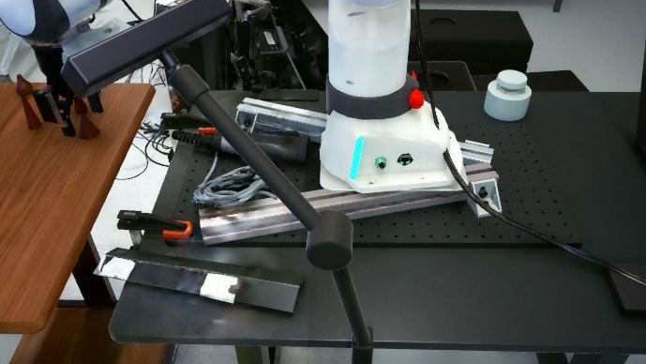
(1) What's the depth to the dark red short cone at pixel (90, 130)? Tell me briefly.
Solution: Looks like 1002 mm.
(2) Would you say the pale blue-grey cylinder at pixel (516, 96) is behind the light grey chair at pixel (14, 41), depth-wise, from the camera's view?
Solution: No.
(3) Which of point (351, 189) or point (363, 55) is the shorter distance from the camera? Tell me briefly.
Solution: It's point (363, 55).
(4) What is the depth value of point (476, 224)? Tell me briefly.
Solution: Looks like 837 mm.
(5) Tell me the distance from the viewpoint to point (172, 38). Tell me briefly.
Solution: 513 mm or so.
